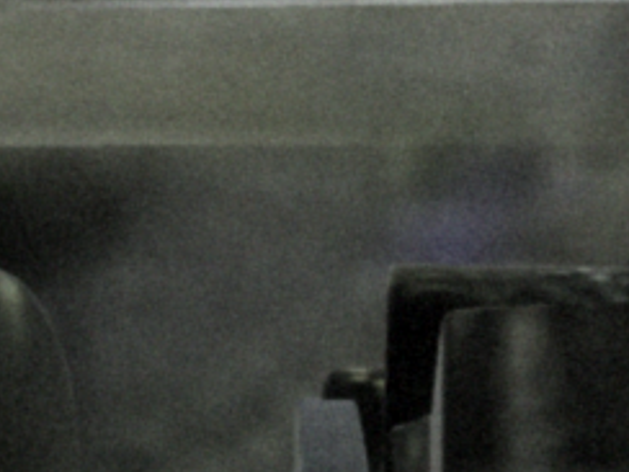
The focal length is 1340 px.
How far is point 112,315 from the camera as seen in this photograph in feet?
1.191

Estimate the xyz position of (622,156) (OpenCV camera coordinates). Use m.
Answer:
(0.078, -0.020, 0.347)

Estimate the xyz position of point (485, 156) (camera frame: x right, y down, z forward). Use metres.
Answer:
(0.044, -0.021, 0.349)

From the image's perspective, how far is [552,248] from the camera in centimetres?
35.2

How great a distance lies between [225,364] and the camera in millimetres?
364

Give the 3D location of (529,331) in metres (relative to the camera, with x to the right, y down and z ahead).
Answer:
(0.021, 0.009, 0.132)

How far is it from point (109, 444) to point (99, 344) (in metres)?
0.029

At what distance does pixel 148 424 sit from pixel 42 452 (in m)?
0.094

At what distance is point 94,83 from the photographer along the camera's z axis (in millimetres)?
367

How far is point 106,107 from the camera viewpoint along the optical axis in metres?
0.362

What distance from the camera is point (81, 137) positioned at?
0.356 m

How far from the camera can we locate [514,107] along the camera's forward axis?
354mm

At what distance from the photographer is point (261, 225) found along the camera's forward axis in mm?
356

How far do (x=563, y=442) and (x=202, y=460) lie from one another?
0.825 ft

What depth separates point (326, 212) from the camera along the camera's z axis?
354 mm
